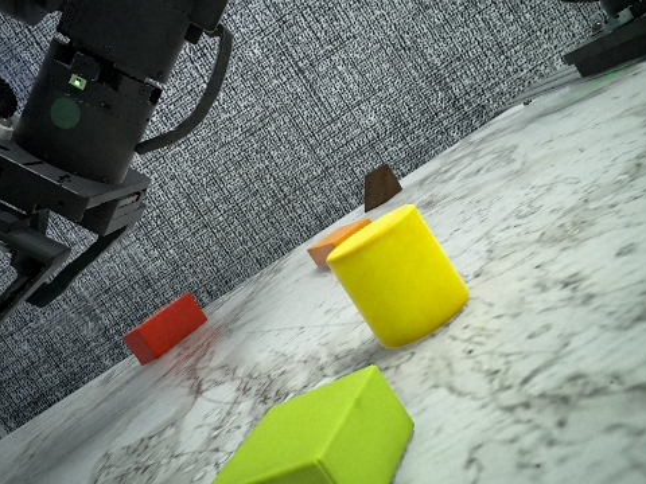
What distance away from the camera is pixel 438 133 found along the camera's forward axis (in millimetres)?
747

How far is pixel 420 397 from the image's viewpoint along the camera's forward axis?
0.448ft

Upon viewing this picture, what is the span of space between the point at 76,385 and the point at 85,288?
122mm

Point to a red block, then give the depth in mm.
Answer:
(148,332), 500 mm

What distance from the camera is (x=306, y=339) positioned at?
0.829 feet

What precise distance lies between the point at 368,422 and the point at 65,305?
0.726m

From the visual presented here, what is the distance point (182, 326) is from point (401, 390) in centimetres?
40.0

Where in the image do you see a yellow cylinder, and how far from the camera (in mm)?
(408, 278), 166 mm

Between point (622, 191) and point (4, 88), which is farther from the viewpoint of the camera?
point (4, 88)

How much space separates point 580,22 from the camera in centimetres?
73.4

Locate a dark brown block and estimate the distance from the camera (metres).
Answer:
[381, 184], 0.549 metres

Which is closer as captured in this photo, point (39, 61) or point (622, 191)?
point (622, 191)

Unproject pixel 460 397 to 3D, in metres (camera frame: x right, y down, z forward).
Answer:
(0.027, 0.031, 0.125)

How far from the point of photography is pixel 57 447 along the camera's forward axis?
0.395m

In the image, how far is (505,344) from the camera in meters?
0.135

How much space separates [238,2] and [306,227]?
0.274 m

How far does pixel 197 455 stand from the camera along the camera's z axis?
19.7 centimetres

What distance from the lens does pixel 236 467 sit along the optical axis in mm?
117

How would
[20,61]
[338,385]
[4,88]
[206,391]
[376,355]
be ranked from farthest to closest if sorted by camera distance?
[20,61] → [4,88] → [206,391] → [376,355] → [338,385]

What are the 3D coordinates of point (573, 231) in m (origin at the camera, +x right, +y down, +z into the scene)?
(0.070, -0.003, 0.175)
